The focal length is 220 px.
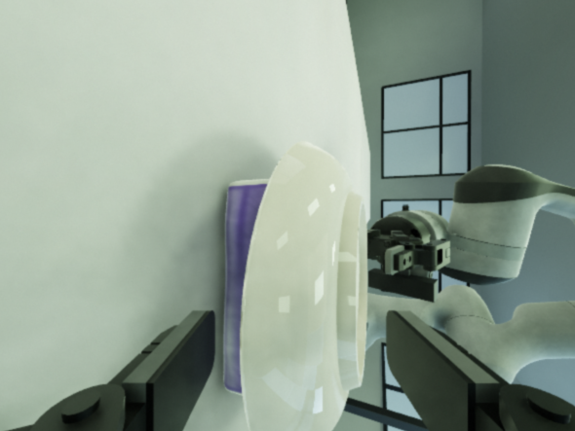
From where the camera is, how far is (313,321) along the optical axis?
8.2 centimetres

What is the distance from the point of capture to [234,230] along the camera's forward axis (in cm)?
12.7

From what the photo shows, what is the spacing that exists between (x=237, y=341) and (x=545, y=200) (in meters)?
0.432

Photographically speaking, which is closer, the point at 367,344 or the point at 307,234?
the point at 307,234

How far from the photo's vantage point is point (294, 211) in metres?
0.088

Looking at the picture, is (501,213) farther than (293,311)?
Yes

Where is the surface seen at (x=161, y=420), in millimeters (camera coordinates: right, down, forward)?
(-27, 45, 50)

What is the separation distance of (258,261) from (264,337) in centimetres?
2.5

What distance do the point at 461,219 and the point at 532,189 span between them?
0.280 feet

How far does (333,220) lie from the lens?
0.099m

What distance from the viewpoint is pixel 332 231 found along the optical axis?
97 mm

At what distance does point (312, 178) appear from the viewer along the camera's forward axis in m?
0.102

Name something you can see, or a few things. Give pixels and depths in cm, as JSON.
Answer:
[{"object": "white plate", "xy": [286, 314], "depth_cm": 7.8}]

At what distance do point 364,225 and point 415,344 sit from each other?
0.405ft

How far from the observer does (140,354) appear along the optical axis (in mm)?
62

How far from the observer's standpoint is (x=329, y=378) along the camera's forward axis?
0.091 m

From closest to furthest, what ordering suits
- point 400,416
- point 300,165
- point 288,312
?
point 288,312 → point 300,165 → point 400,416

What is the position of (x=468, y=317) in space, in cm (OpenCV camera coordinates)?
(45.0, 25.5, 56.2)
